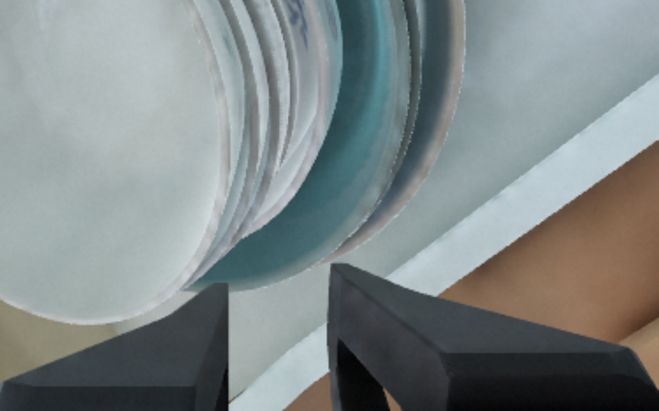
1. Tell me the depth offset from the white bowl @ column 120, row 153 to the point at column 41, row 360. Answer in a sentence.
Compared with the white bowl @ column 120, row 153, the point at column 41, row 360 is farther from the lens by 0.128 m.
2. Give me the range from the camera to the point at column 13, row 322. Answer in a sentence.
The point at column 13, row 322 has a depth from the camera of 0.432 m.
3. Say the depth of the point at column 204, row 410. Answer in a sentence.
The range from the camera to the point at column 204, row 410 is 0.111 m.
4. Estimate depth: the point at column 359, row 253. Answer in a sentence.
Looking through the camera, the point at column 359, row 253 is about 0.406 m away.
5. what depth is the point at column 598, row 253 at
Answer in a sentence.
The range from the camera to the point at column 598, row 253 is 0.377 m.
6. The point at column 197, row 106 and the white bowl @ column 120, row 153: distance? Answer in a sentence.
The estimated distance from the white bowl @ column 120, row 153 to the point at column 197, row 106 is 0.031 m.
